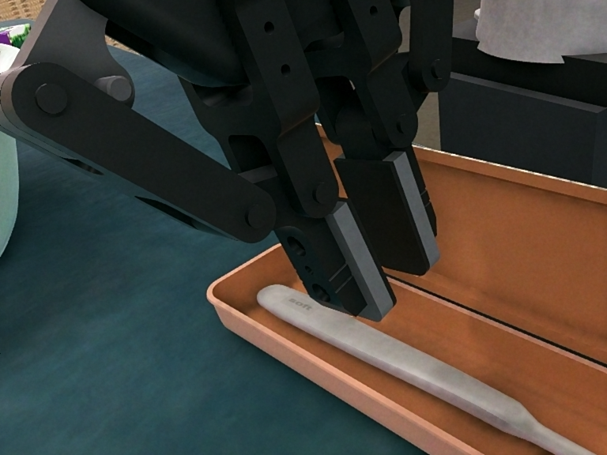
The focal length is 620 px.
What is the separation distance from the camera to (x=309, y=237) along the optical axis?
0.152 metres

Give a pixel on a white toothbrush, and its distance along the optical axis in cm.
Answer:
(344, 327), 22.9 cm

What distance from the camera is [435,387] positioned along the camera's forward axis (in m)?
0.197

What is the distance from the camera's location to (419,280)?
22.6 cm

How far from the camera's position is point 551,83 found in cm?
41.3

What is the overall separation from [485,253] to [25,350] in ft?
0.630

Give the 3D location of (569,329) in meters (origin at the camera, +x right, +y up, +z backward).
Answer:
(0.081, -0.031, -0.190)

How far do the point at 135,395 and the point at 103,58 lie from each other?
0.488 feet

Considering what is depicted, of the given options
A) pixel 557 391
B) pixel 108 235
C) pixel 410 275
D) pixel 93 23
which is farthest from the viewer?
pixel 108 235

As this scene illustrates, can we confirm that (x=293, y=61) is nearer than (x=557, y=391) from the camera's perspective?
Yes

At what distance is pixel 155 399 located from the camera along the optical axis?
0.227 meters

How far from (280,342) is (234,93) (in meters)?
0.094

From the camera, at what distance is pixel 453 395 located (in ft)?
0.632

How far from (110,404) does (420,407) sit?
112 millimetres

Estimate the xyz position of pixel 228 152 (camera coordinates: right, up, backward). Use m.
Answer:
(-0.019, 0.019, -0.153)

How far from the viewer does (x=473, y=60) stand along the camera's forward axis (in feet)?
1.518

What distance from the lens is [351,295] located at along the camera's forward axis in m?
0.163

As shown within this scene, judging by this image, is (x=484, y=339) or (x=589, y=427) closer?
(x=589, y=427)
